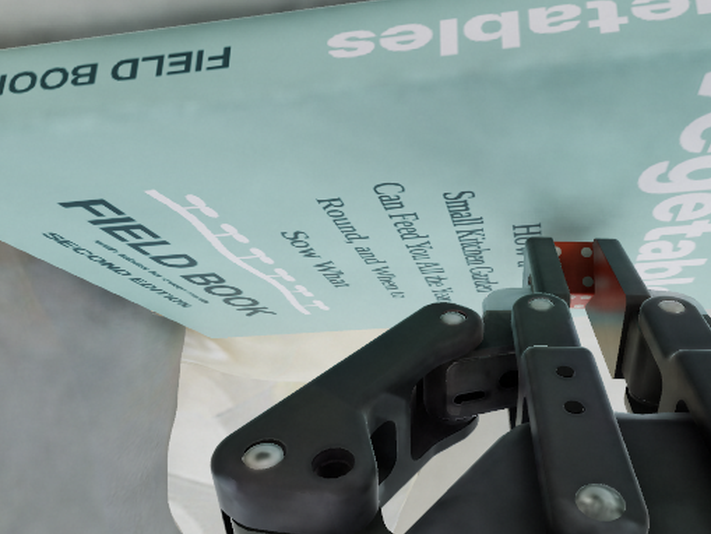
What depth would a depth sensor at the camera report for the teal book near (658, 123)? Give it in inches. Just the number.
4.6
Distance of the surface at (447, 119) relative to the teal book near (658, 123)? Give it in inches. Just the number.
1.7
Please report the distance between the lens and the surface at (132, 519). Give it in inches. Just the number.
12.1
